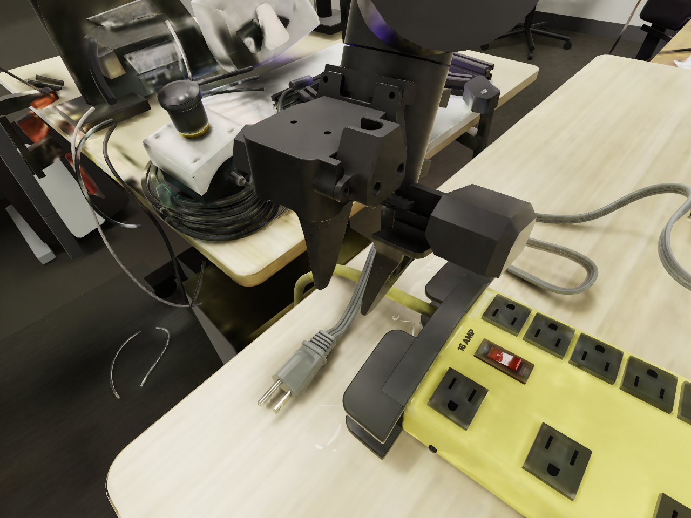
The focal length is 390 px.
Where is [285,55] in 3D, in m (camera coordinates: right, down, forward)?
(-0.126, -0.427, 0.813)

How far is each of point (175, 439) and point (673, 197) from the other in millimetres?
516

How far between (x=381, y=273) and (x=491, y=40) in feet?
0.466

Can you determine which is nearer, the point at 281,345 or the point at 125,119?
the point at 281,345

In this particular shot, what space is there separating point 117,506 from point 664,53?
124.9 centimetres

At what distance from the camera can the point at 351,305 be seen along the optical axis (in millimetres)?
319

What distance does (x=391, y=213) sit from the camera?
19.02 inches

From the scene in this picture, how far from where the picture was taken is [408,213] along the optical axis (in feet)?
0.709

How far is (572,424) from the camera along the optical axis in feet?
0.701

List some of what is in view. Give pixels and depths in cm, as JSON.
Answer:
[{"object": "grey cable", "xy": [667, 256], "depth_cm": 27.2}, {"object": "gray plug", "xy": [295, 375], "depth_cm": 26.9}, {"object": "emergency stop button", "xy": [187, 164], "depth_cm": 37.5}]

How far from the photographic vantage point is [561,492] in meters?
0.193

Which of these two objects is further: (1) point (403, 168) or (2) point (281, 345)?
(2) point (281, 345)

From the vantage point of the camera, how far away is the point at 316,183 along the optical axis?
0.158 meters

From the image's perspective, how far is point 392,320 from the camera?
319mm

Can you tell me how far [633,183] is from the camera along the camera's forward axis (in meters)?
0.426

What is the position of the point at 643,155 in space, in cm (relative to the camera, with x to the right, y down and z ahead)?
(35.4, -12.3, 46.2)

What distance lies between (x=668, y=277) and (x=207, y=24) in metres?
0.692

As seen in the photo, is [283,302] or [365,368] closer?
[365,368]
